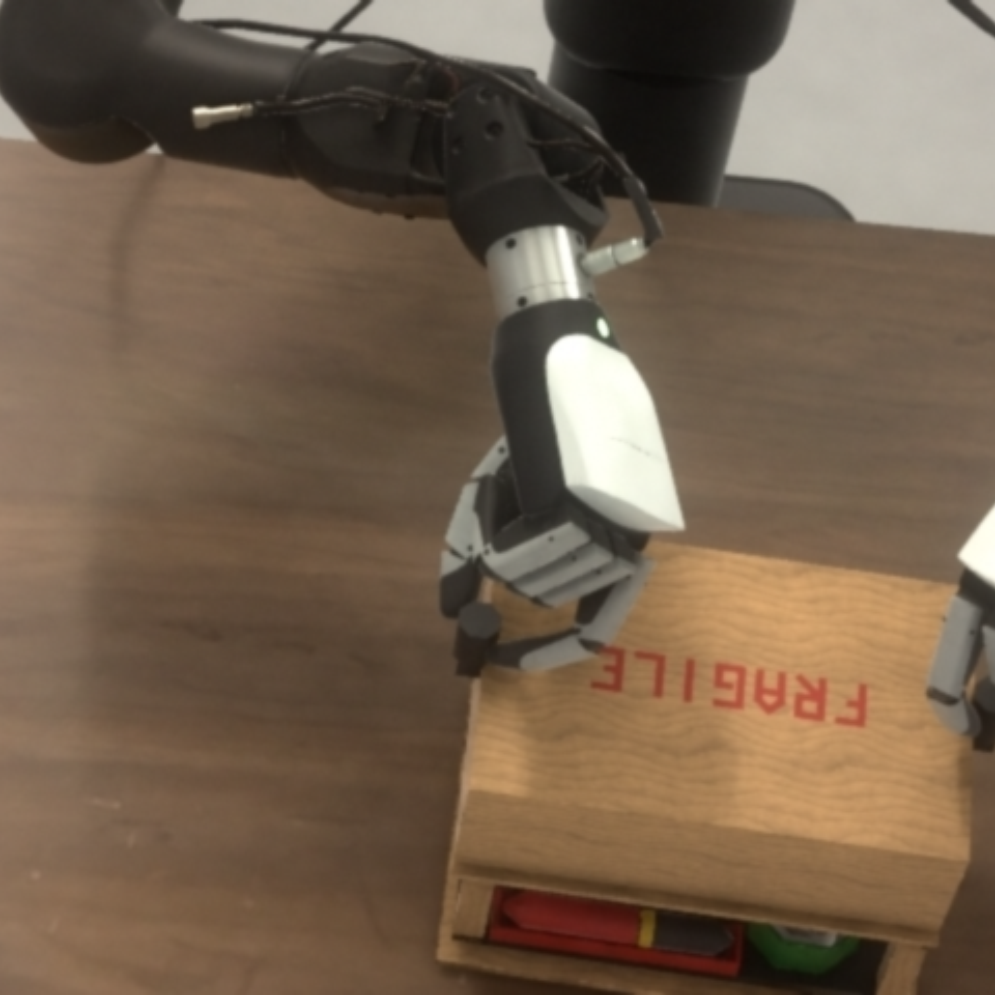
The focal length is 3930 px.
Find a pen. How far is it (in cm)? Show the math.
Location: (542, 917)
Edges: (504, 905), (640, 926)
Span in the image = sqrt((640 - 504)^2 + (926 - 905)^2) = 138 px
Physical span ≈ 6.7 cm
Depth = focal length * physical span / span in the image = 3930 * 6.7 / 138 = 190.8 cm
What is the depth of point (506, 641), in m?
1.816
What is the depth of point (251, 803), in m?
1.961
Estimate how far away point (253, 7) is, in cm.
327.7
